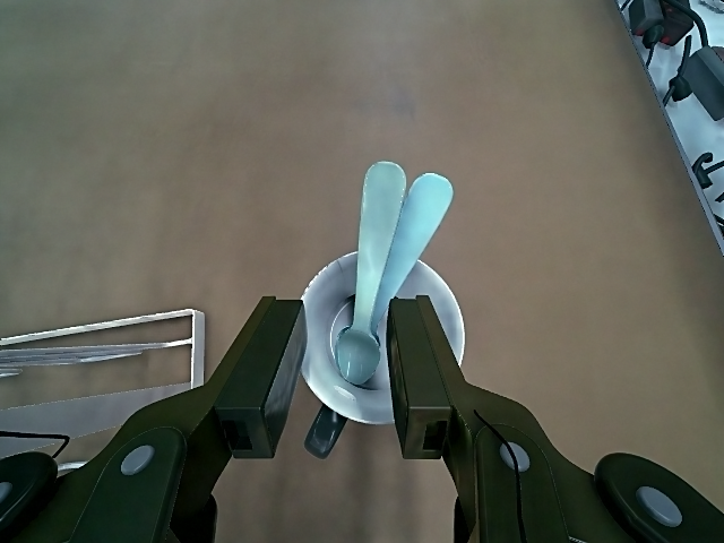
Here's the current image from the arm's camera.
Prompt: Say whether the blue spoon at 414,235 is located less than 100mm from the camera that shot this.
Response: no

Prompt: What's the camera depth reading for the white cup rack at 80,410 in mm?
Response: 119mm

Prompt: depth of the spot at 201,316
In mm, please.
Response: 223mm

